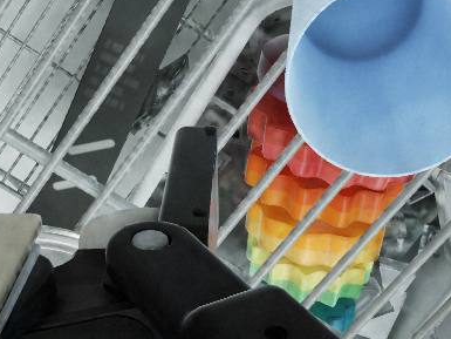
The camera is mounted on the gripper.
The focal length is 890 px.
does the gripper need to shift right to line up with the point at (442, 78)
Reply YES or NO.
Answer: YES.
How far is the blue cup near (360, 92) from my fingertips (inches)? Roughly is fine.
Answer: Estimated at 3 inches.
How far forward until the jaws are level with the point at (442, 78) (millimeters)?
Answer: It's 66 millimeters.
